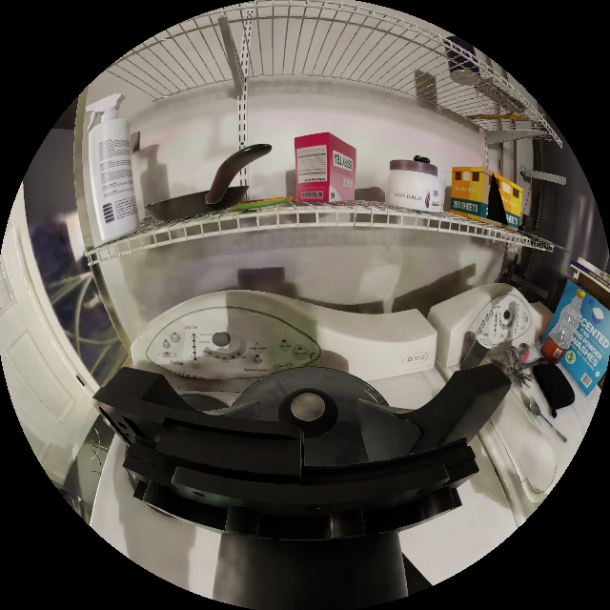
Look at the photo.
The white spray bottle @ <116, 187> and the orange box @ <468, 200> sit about 69 centimetres from each other.
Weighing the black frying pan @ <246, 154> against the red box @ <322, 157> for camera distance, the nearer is the black frying pan.
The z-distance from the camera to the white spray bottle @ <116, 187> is 20 centimetres.
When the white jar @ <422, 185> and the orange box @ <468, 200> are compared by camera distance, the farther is the orange box.
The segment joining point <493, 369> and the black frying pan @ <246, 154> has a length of 21 centimetres.
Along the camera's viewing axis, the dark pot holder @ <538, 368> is 31 centimetres out.
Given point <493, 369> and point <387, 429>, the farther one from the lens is point <387, 429>.
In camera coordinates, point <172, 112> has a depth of 33 centimetres.
